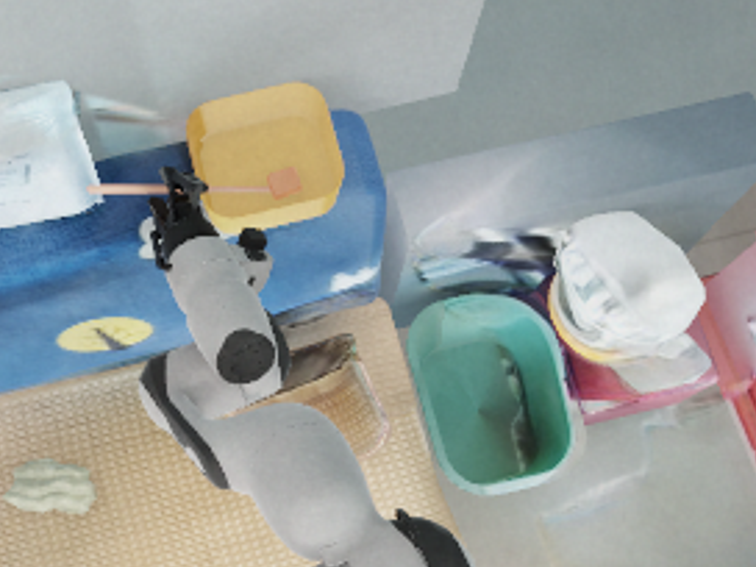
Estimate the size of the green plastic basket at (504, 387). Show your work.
Real size ≈ 38.0 cm
Edges: (468, 294), (523, 488)
Size in pixels = √((523 - 468)² + (488 - 294)²) = 202 px
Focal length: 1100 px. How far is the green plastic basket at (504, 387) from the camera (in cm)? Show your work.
Distance = focal length × real size / size in pixels = 1100 × 38.0 / 202 = 206.9 cm
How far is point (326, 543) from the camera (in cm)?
100.3
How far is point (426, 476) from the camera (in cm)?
185.0
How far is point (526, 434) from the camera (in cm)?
224.7
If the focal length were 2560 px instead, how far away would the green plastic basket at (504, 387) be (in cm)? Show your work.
Distance = focal length × real size / size in pixels = 2560 × 38.0 / 202 = 481.6 cm
